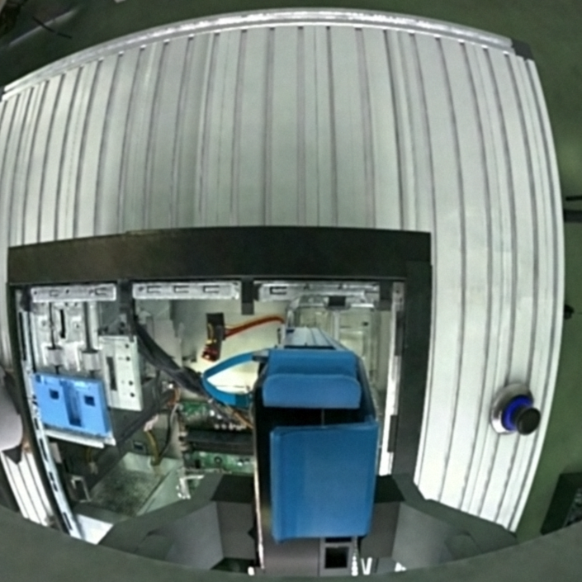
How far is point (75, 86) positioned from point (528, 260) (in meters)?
0.735

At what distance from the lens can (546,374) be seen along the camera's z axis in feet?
1.260

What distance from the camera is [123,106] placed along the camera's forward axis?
0.392 meters

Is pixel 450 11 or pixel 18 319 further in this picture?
pixel 450 11

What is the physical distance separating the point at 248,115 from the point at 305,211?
149 millimetres

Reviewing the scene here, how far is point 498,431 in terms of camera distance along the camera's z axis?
0.371 meters

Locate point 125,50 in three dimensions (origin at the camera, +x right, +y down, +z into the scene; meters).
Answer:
(-0.265, -0.383, 0.390)

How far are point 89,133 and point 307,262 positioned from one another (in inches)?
16.53

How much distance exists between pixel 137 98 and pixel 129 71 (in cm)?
6.2

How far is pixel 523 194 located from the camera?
1.200 feet

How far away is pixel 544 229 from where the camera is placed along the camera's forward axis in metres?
0.366

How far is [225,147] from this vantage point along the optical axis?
387mm

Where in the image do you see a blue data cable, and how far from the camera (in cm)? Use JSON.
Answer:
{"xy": [218, 367], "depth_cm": 26.4}

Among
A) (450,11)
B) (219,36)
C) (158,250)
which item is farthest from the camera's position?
(450,11)

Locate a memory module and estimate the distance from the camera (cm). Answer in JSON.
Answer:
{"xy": [218, 436], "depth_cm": 36.7}

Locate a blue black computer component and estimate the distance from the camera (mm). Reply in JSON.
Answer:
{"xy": [307, 485], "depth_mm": 57}

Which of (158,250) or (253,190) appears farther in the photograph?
(253,190)

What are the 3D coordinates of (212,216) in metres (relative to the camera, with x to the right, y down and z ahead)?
(-0.095, -0.090, 0.391)

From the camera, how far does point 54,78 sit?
397 millimetres

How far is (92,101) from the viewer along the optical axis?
40.6 centimetres
